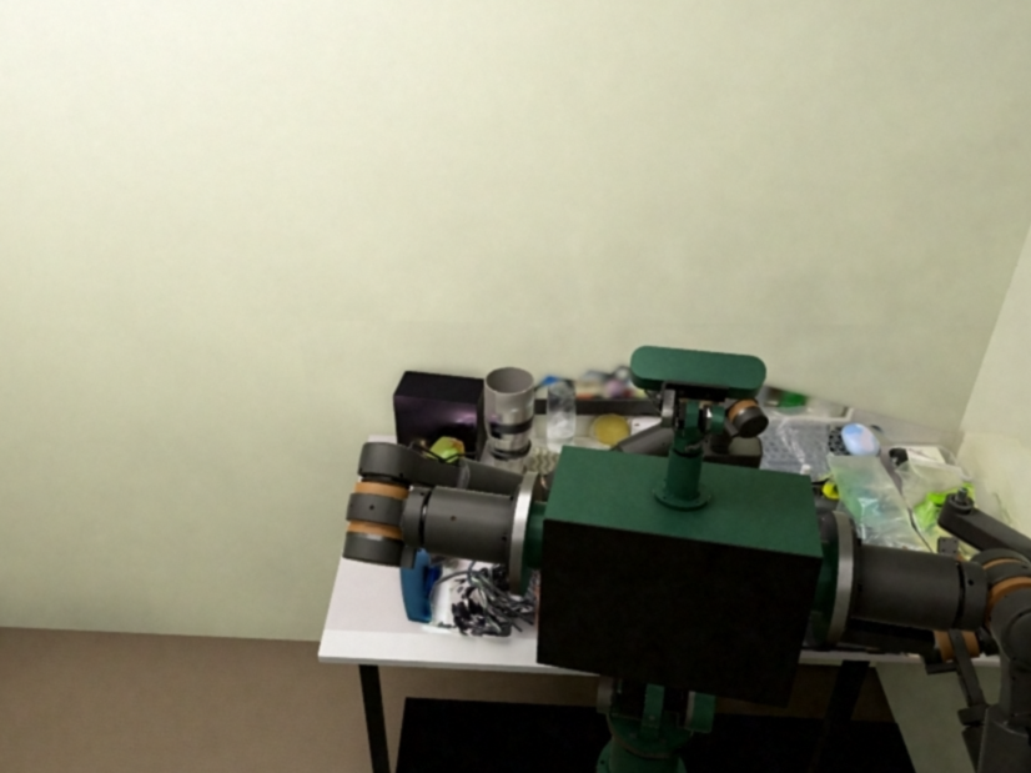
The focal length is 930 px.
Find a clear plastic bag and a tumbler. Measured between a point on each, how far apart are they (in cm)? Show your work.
Clear plastic bag: at (931, 475), depth ≈ 179.8 cm
Tumbler: at (509, 418), depth ≈ 187.0 cm
Gap in the image plane ≈ 81.3 cm
Depth gap = 187.0 - 179.8 = 7.2 cm
Straight-line distance = sqrt(gap in the image plane^2 + depth gap^2) = sqrt(81.3^2 + 7.2^2) = 81.6 cm
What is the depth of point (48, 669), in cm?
255.3
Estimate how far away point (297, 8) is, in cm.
162.4
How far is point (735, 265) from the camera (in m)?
1.819
